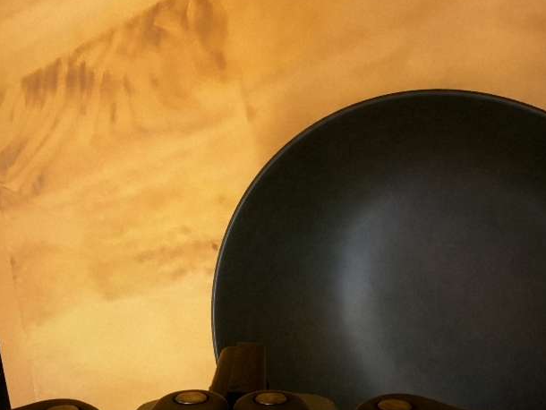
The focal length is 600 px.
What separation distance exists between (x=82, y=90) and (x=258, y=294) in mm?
186

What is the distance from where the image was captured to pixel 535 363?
0.802 ft

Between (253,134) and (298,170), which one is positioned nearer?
(298,170)

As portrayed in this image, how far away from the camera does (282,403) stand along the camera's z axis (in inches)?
3.65

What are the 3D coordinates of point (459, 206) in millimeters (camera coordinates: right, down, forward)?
(79, 1, 255)

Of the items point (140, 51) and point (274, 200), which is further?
point (140, 51)

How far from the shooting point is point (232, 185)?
31.8 cm

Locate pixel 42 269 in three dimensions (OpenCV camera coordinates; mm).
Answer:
(-149, 42, 391)

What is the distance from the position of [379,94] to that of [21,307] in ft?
0.908

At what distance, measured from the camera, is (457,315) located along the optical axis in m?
0.261

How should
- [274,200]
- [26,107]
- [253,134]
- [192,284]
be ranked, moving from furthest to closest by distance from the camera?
[26,107] → [192,284] → [253,134] → [274,200]

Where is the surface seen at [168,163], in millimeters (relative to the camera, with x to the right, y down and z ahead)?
(-58, -23, 338)

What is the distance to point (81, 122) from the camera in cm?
36.9

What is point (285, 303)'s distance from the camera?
0.900 feet

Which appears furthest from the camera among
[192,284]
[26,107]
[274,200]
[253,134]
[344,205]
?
[26,107]

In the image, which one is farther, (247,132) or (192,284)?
(192,284)

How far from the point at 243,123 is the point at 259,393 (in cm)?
22.8

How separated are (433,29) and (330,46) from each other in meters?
0.049

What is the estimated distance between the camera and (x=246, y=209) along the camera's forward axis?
0.786ft

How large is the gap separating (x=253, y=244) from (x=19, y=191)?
8.56 inches

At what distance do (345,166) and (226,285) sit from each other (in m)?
0.070

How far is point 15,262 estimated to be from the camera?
404mm

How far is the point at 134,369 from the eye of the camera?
0.356 m
